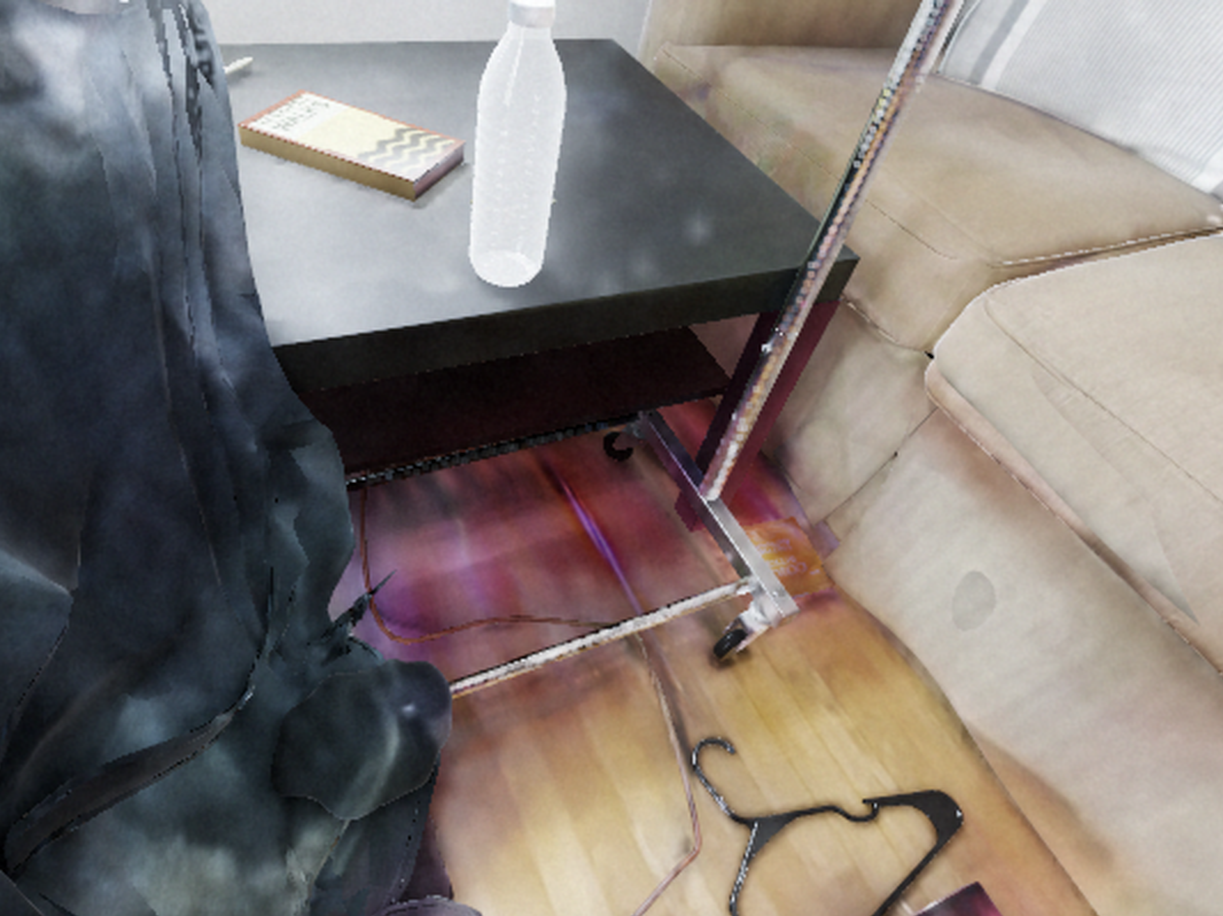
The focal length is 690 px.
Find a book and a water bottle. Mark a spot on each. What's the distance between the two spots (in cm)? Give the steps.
Book: at (317, 118), depth ≈ 67.9 cm
Water bottle: at (510, 226), depth ≈ 52.1 cm
Difference in the image plane ≈ 25.2 cm
Depth difference = 67.9 − 52.1 = 15.8 cm
Total distance = √(difference in the image plane² + depth difference²) = √(25.2² + 15.8²) = 29.7 cm
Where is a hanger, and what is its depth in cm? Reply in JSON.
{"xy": [944, 827], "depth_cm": 76.7}
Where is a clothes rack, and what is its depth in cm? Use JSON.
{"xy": [875, 134], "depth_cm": 53.5}
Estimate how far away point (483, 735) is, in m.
0.777
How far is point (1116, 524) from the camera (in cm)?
57.6
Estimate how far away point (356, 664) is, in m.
0.702
